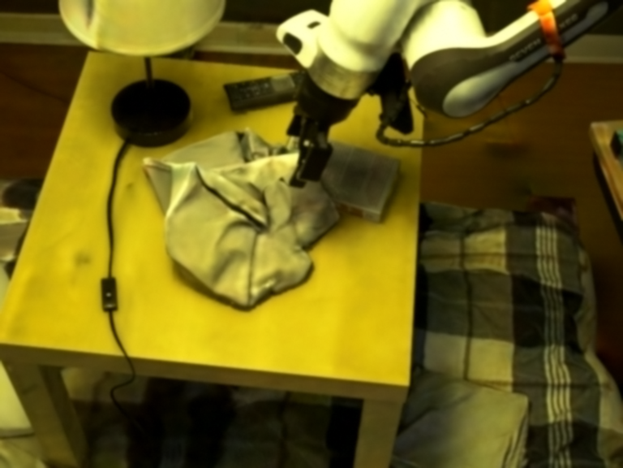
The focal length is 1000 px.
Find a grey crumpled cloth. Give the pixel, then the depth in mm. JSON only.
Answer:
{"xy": [231, 261], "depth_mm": 1341}

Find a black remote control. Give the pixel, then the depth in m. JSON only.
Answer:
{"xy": [262, 93], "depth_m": 1.547}

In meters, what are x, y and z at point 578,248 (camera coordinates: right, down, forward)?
(0.524, 0.028, 1.961)

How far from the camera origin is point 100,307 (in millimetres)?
1342

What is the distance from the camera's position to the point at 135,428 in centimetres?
170.8

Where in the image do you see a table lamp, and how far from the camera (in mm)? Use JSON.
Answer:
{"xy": [161, 118], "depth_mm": 1507}

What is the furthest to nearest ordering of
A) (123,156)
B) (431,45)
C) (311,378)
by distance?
(123,156) > (311,378) > (431,45)

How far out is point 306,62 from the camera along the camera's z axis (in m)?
1.20

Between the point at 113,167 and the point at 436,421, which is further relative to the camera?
the point at 436,421

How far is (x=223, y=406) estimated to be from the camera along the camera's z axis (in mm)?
1712

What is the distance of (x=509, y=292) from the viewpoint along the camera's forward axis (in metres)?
1.83

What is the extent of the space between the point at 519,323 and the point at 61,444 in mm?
814

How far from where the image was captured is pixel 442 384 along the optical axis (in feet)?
5.59

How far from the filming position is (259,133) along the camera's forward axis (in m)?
1.53

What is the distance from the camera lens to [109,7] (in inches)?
49.09

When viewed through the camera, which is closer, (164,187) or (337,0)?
(337,0)

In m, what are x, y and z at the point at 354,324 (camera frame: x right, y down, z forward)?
(0.058, 0.121, 1.336)

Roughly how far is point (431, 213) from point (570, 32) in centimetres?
92.8

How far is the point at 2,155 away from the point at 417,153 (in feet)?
5.74

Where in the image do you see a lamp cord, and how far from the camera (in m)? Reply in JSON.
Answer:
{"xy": [111, 296], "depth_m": 1.340}

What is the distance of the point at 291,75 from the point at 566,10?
1.902 ft
